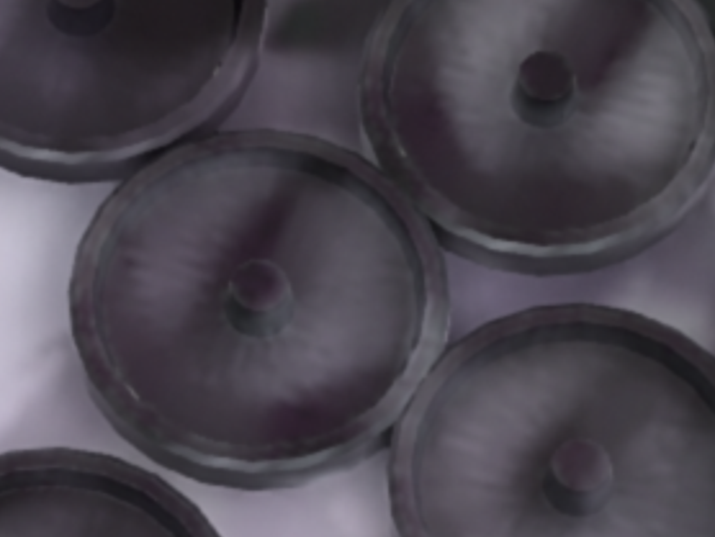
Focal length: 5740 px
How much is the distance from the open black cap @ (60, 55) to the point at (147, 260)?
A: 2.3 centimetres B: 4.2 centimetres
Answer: A
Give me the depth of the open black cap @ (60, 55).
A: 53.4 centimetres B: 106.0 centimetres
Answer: A
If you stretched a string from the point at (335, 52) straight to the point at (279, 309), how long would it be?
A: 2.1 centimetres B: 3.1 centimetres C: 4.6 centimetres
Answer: B
